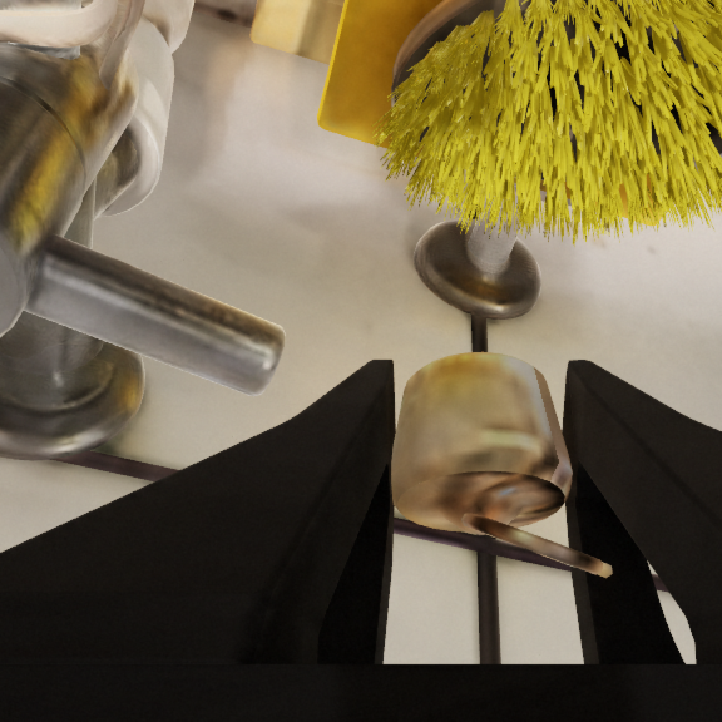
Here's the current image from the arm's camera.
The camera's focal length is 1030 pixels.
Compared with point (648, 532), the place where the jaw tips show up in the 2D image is higher.
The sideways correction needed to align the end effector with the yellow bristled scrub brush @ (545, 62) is 2.0 cm to the right.
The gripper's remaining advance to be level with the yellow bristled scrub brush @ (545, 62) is 14.3 cm.
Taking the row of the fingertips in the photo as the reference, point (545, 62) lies above it.
